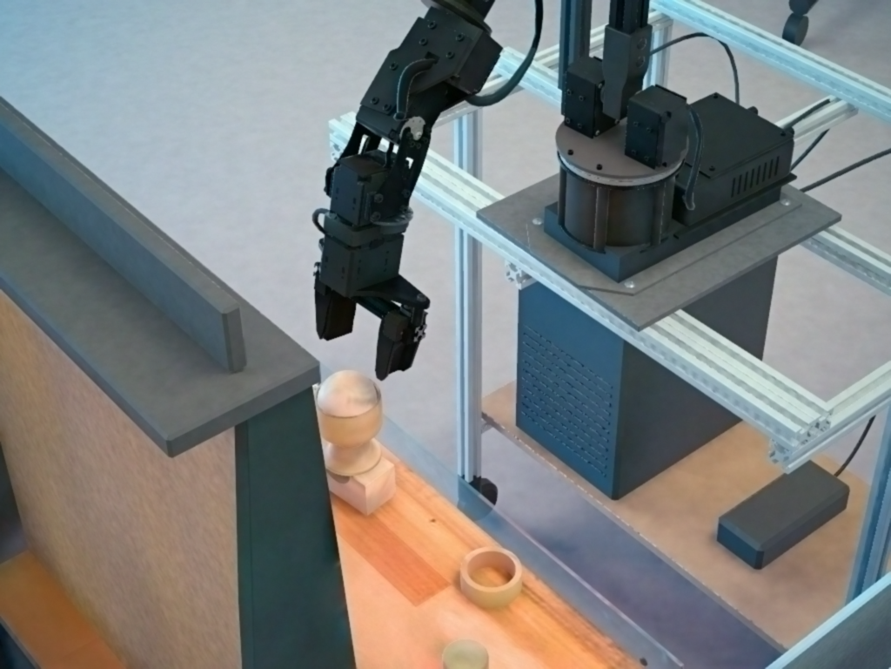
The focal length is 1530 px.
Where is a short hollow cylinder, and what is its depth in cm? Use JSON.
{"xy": [484, 559], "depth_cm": 102.5}
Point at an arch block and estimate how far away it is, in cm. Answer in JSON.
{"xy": [367, 486], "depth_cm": 105.3}
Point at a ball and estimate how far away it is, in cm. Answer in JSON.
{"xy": [334, 396], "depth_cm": 102.3}
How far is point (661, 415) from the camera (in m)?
1.56
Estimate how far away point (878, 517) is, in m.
1.24
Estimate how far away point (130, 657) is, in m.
0.95
